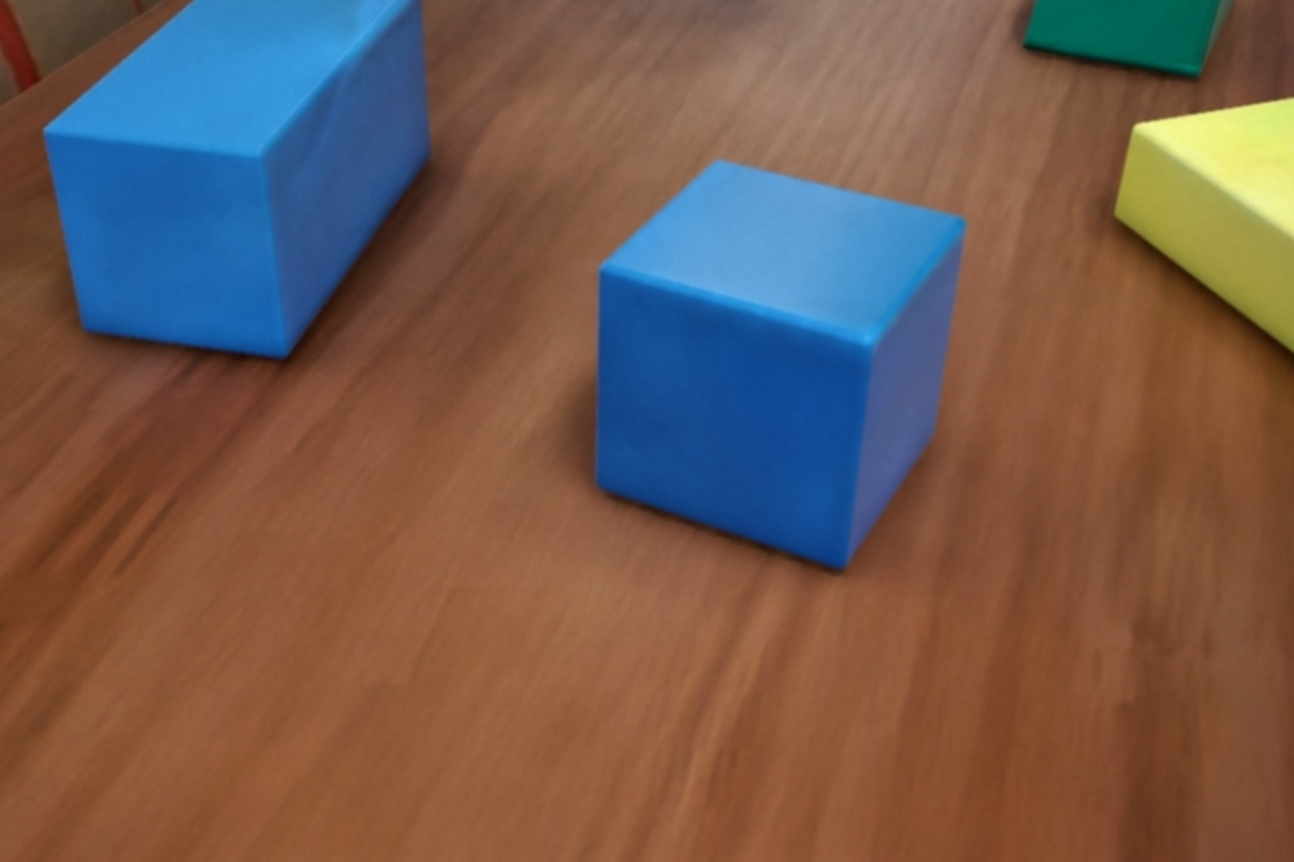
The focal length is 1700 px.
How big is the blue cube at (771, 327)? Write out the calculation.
Actual size: about 4.0 cm
Opposite edges: (724, 530), (806, 181)
Size in pixels = sqrt((806 - 724)^2 + (530 - 181)^2) = 359 px
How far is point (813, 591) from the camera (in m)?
0.177
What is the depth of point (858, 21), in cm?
30.6
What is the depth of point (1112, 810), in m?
0.152
